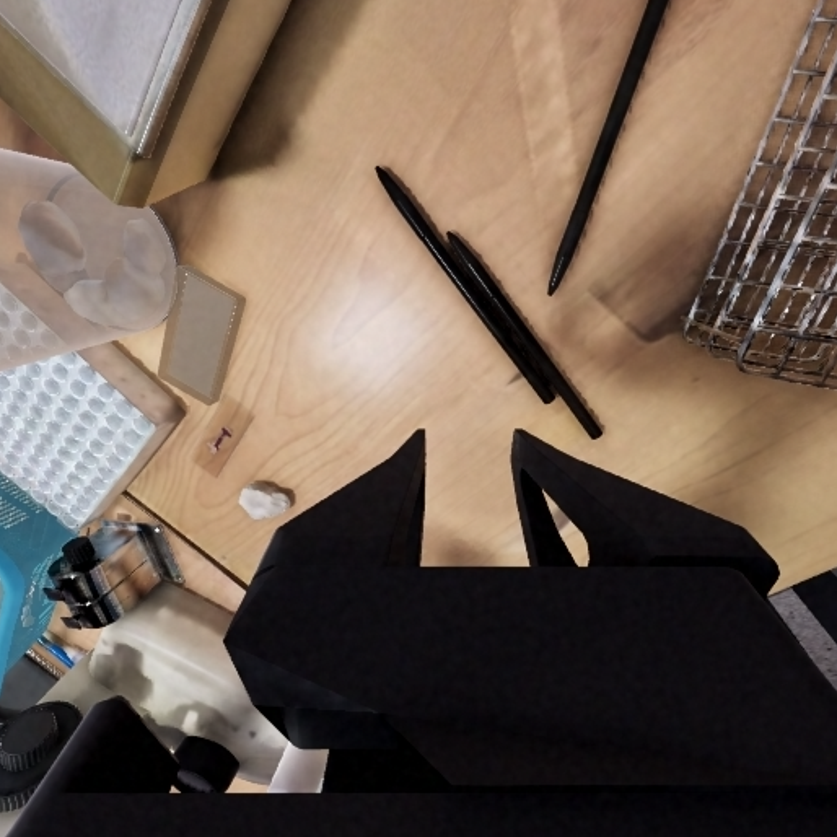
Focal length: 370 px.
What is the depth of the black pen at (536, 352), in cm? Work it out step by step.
True span ≈ 14.2 cm
Edges: (447, 231), (599, 437)
Span in the image = √((599 - 447)² + (437 - 231)²) = 256 px
Depth = focal length × true span / span in the image = 370 × 14.2 / 256 = 20.5 cm
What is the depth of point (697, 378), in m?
0.198
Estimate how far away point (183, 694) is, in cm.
31.8
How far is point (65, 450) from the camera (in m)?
0.279
